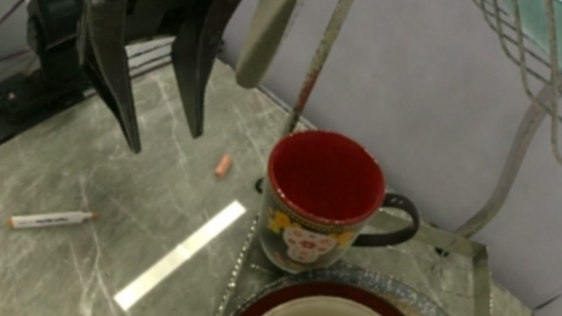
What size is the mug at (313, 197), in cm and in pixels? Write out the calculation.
Physical size ≈ 12.0 cm
Opposite edges: (259, 215), (383, 176)
Size in pixels = √((383 − 259)² + (215 − 176)²) = 130 px
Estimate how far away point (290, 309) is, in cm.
24.6
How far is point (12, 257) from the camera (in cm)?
26.2
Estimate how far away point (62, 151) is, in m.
0.362
